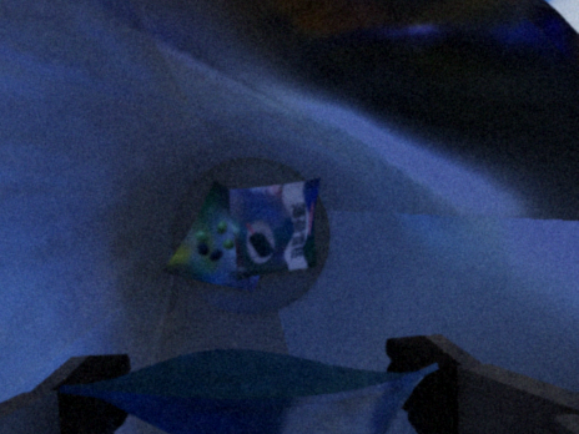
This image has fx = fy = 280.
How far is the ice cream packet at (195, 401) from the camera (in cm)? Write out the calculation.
Actual size ≈ 6.7 cm
Edge pixels: (58, 392), (395, 416)
Size in the image = √((395 − 58)² + (416 − 392)²) = 338 px
Distance from the camera = focal length × actual size / size in the image = 280 × 6.7 / 338 = 5.6 cm
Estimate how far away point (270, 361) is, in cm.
7.1
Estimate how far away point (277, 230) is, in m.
0.272
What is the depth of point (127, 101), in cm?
12.8
